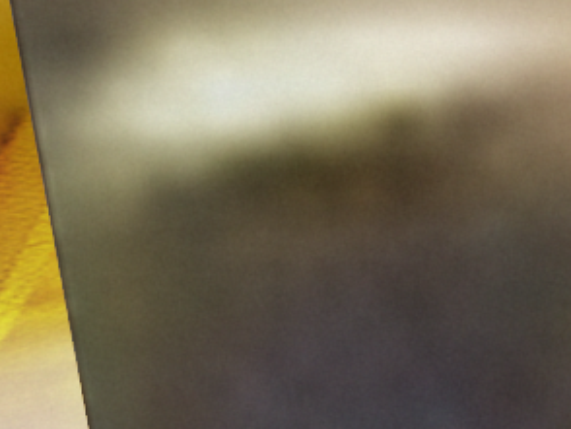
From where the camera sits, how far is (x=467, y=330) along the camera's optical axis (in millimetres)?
52

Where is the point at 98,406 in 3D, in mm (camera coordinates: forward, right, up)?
(56, -12, -13)

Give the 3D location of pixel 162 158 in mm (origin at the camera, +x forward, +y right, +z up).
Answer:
(48, -7, 3)

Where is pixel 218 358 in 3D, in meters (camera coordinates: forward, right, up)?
(0.054, -0.004, -0.009)

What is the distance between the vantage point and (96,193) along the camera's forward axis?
0.049 m

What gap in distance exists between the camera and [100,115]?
0.155ft

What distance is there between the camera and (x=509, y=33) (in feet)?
0.144

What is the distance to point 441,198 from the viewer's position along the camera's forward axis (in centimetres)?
4.8

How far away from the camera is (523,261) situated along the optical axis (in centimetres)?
5.0

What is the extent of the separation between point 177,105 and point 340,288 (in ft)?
0.050

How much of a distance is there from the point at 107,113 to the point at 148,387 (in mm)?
19

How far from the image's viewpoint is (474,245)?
5.0 centimetres

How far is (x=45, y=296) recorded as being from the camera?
34.6 centimetres

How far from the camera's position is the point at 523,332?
0.171 feet
